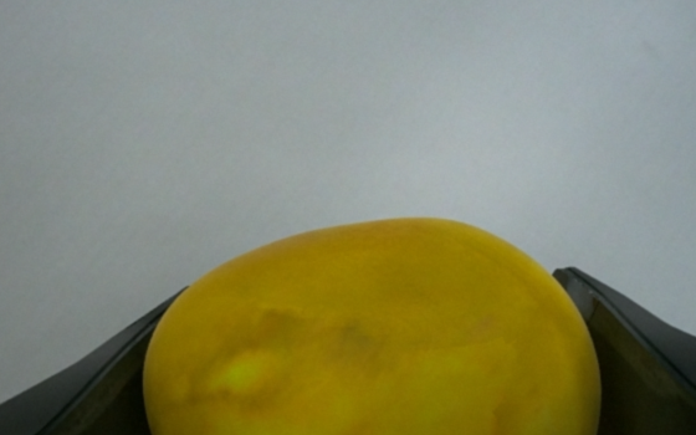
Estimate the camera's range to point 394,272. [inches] Estimated at 4.1 inches.
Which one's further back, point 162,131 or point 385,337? I'd go with point 162,131.
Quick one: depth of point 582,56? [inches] About 9.2 inches.
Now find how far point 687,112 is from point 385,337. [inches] 6.7 inches or so.
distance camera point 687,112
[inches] The depth is 8.9 inches.
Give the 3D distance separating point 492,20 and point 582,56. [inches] Roughly 1.2 inches in a straight line.
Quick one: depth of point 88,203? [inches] The camera is 9.2 inches from point 88,203.
